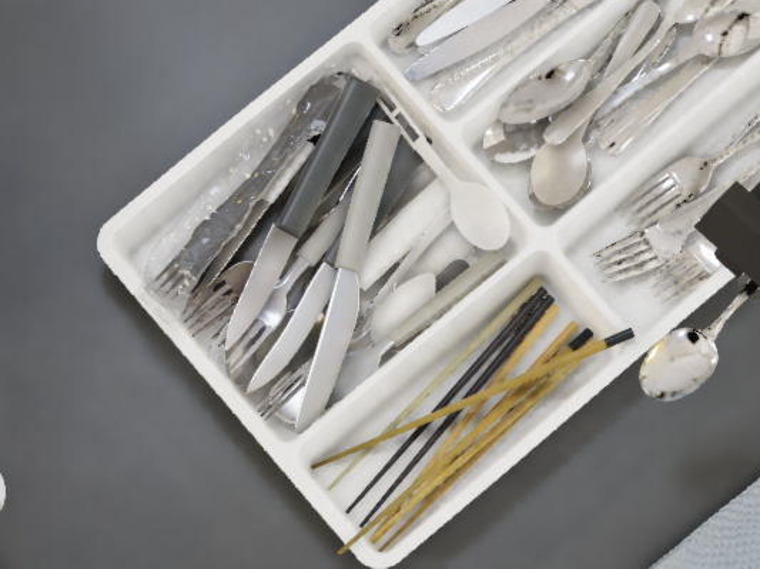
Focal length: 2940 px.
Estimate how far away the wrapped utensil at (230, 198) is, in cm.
197.8
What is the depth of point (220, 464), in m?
1.892
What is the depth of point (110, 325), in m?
1.911
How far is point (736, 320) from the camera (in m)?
1.918
